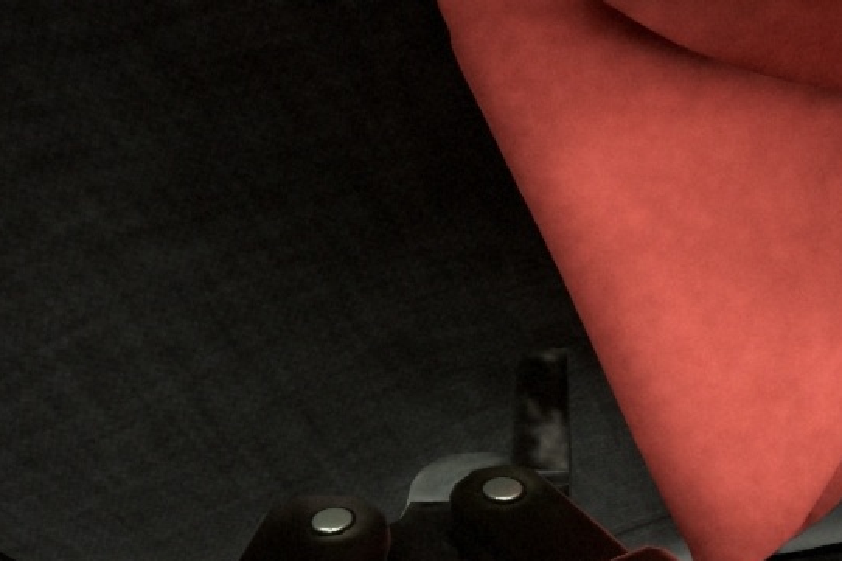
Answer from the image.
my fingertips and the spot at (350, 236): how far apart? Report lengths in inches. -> 3.0 in
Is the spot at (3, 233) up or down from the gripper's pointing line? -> up
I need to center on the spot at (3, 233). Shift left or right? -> left
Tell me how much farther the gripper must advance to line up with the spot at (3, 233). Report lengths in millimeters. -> 5 mm
